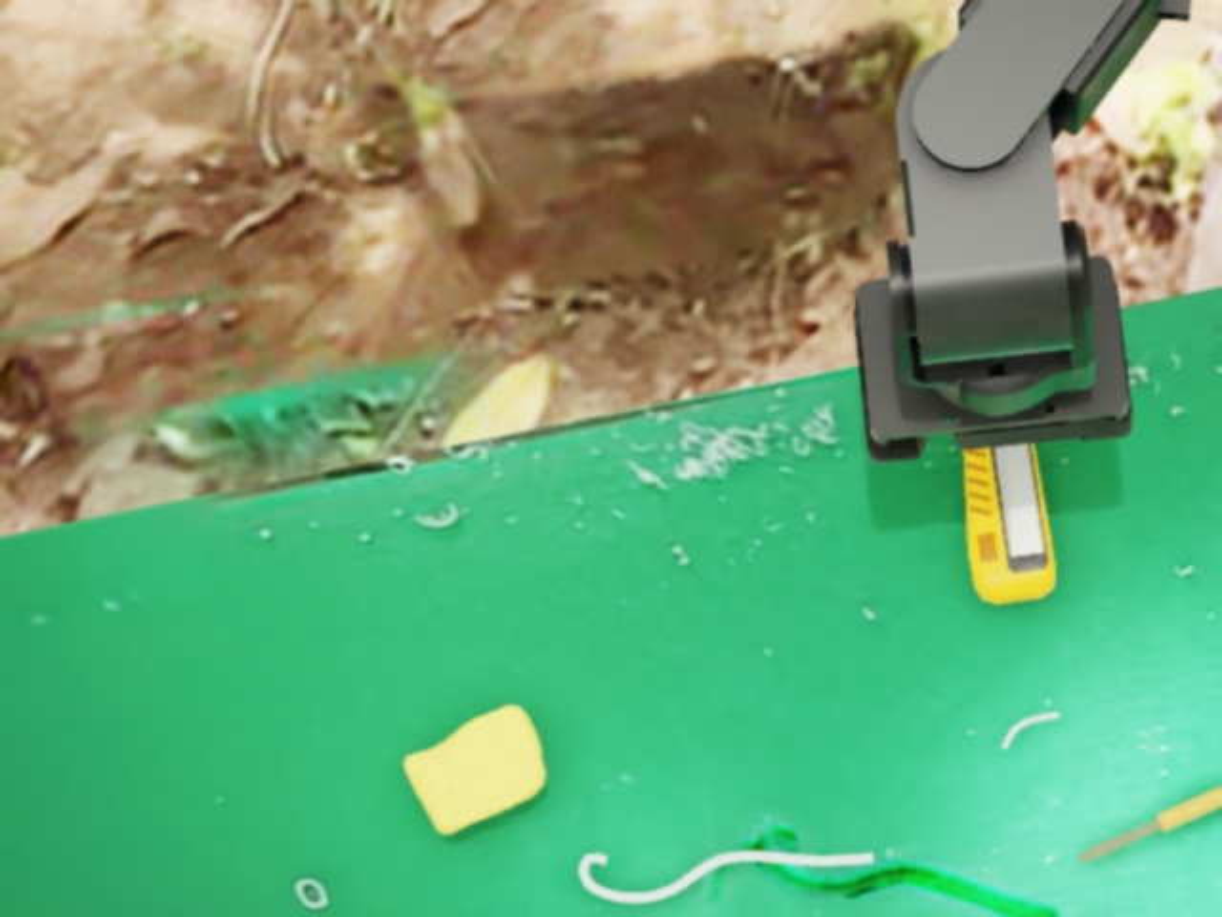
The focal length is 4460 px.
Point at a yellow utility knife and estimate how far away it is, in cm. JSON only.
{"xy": [1009, 503], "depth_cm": 187.0}
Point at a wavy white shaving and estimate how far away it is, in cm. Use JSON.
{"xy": [728, 856], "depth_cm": 185.8}
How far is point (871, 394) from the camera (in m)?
1.77
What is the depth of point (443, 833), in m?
1.87
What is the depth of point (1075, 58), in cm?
166.4
